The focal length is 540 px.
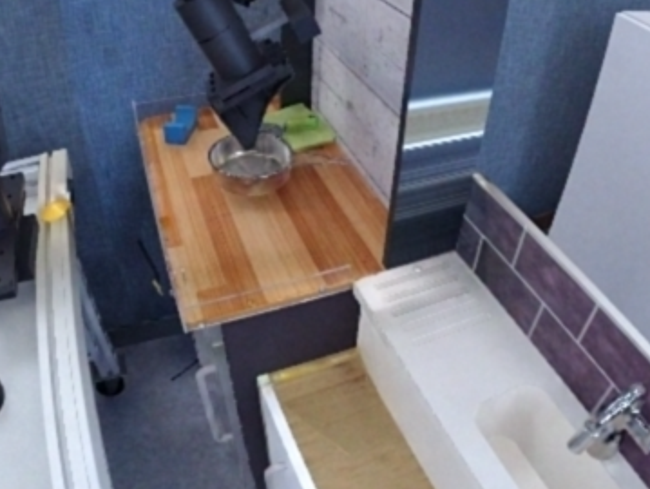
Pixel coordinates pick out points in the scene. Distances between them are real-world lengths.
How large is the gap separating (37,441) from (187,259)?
0.237 meters

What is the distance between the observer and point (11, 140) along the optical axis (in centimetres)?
75.2

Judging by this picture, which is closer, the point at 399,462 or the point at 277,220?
the point at 399,462

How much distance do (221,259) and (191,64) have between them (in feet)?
1.310

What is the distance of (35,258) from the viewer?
534mm

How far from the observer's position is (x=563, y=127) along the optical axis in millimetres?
1232

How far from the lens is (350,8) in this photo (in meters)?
0.577

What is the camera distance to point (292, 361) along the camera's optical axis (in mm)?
589

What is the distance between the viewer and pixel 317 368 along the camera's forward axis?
1.953 ft

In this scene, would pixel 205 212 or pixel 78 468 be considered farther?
pixel 205 212

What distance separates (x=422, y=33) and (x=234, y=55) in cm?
24.4

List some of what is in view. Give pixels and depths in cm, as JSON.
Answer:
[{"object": "panel", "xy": [210, 379], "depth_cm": 75.3}, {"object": "silver metal pan", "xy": [258, 180], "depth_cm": 58.5}]

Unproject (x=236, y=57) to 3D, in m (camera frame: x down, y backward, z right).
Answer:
(-0.199, -0.549, -0.097)

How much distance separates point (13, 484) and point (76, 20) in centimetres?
60.9

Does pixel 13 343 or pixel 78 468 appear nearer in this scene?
pixel 78 468

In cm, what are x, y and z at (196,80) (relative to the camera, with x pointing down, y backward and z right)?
(-25.7, -81.7, -20.7)

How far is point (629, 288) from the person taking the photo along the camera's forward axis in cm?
96.4

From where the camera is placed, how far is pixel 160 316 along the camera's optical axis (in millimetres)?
1123
